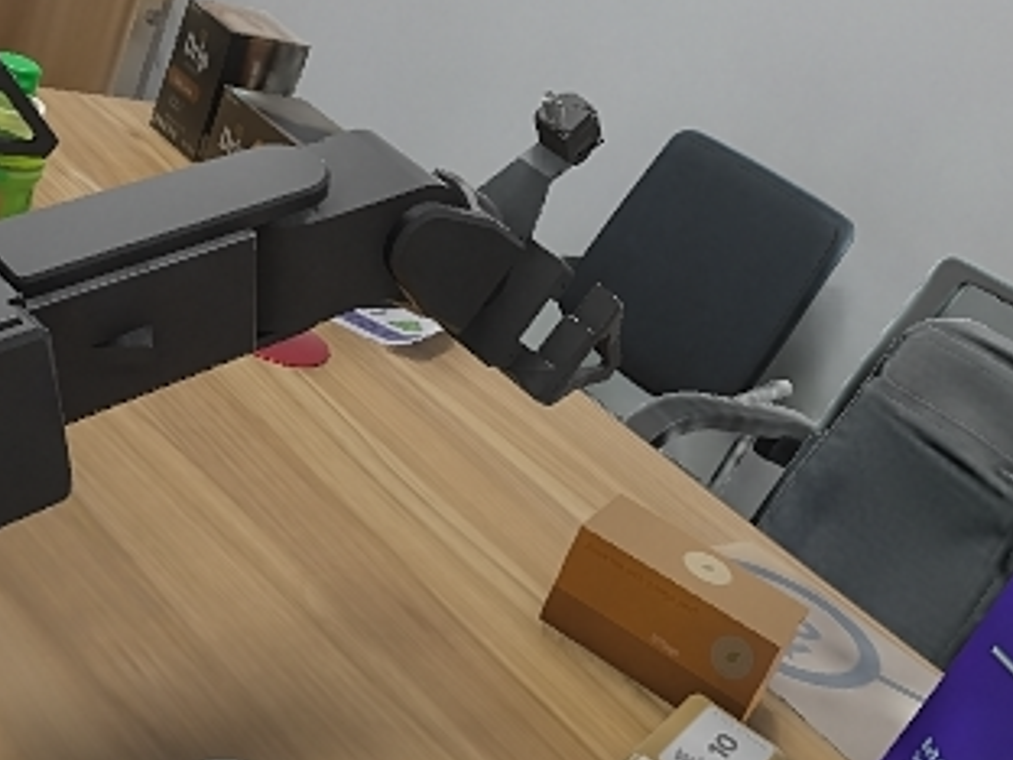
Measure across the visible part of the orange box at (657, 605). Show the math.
Physical size ≈ 15.3 cm
Endpoints: (568, 551), (772, 676)
Size in the image = √((772 − 568)² + (676 − 551)²) = 239 px
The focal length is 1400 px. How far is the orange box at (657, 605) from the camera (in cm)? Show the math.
Distance from the camera = focal length × physical size / size in the image = 1400 × 15.3 / 239 = 89.6 cm
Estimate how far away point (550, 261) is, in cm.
71.2
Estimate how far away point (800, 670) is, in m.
1.014
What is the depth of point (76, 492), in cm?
85.2
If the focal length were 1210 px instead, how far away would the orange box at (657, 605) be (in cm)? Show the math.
Distance from the camera = focal length × physical size / size in the image = 1210 × 15.3 / 239 = 77.5 cm
